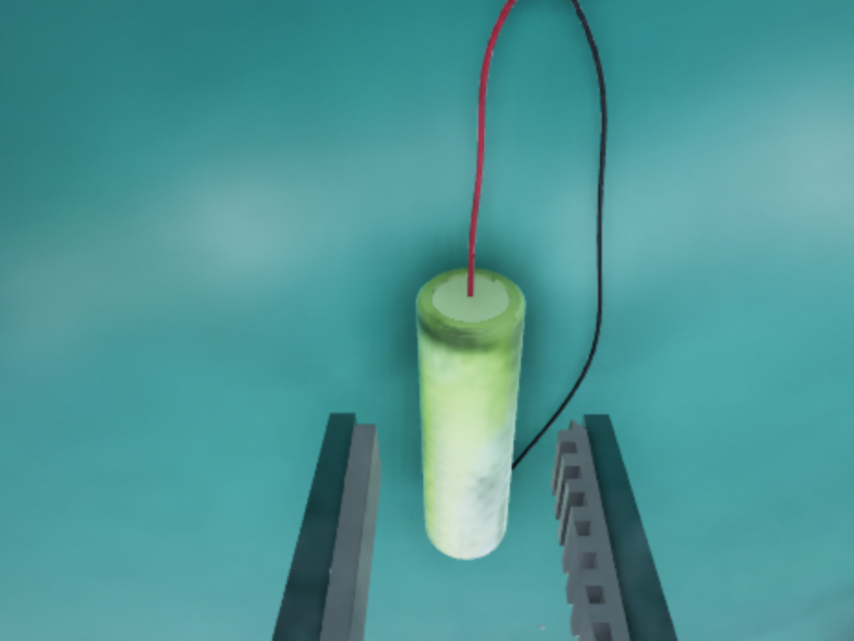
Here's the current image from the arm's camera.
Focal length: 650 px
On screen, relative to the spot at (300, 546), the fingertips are higher.
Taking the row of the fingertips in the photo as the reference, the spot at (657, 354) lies above it.
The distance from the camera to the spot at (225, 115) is 0.078 m.
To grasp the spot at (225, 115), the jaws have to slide left.
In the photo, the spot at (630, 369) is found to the right of the gripper.
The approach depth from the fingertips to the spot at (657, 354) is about 0.014 m.
